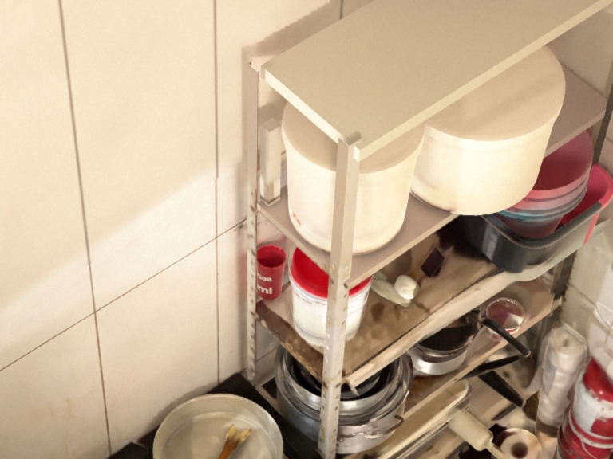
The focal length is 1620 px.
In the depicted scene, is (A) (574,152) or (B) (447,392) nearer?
(A) (574,152)

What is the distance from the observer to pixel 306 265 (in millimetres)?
3590

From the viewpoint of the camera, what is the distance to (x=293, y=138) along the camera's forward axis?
3.18 metres

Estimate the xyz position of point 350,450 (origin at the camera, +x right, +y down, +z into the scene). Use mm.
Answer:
(105, 535, 3916)

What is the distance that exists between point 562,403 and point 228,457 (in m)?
1.07

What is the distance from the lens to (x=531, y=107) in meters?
3.29

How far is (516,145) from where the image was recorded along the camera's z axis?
3256 millimetres

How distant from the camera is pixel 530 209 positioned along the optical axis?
3663 mm

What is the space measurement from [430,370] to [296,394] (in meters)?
0.40

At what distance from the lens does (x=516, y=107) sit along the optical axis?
3290mm

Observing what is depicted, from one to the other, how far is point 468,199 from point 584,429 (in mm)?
1135

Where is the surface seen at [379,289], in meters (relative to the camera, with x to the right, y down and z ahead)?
(0.168, 0.139, 3.730)

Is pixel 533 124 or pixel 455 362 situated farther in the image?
pixel 455 362

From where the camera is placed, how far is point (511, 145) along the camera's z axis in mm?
3251

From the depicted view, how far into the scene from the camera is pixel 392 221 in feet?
10.90

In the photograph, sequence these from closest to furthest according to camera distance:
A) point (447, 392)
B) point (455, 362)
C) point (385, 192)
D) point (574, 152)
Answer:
point (385, 192) → point (574, 152) → point (455, 362) → point (447, 392)

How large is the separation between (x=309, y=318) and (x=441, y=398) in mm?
838
